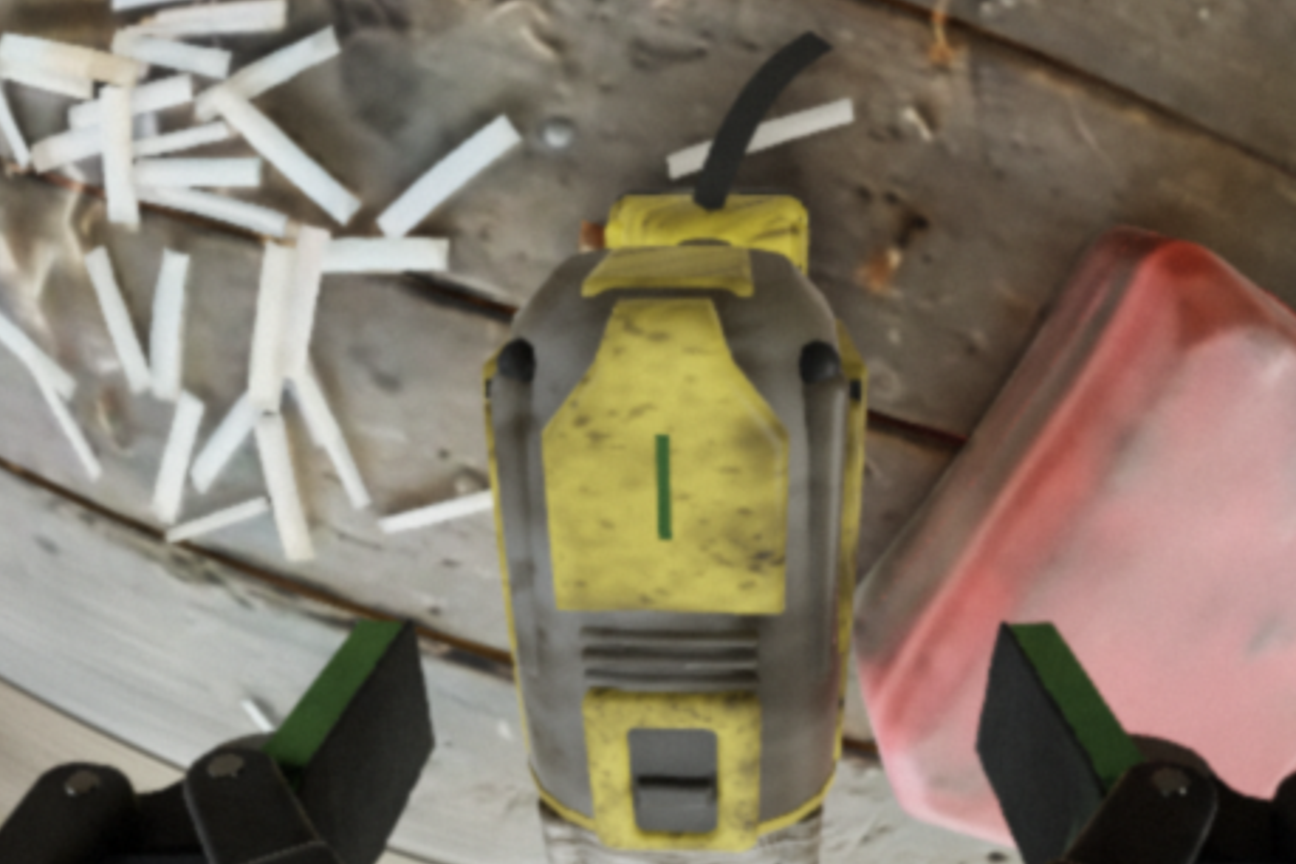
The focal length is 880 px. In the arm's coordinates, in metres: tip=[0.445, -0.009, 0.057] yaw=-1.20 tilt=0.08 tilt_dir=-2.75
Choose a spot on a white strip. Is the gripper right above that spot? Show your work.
White strip: at (57, 55)
Where the gripper would land: (708, 572)
Error right in the picture ≈ -0.297 m
Error up in the picture ≈ 0.137 m
Picture right, in the arm's axes = (cos(yaw), sin(yaw)) = (cos(-1.20), sin(-1.20)) = (0.362, -0.932)
Picture up, in the arm's axes = (-sin(yaw), cos(yaw)) = (0.932, 0.362)
Move = error right × picture right + error up × picture up = -0.297 × (0.362, -0.932) + 0.137 × (0.932, 0.362) = (0.020, 0.326) m
Goal = tip + move = (0.445, -0.009) + (0.020, 0.326) = (0.465, 0.317) m
Distance to move = √(0.020² + 0.326²) = 0.327 m
Lined up (within 0.02 m)? 0.327 ≥ 0.02, so no
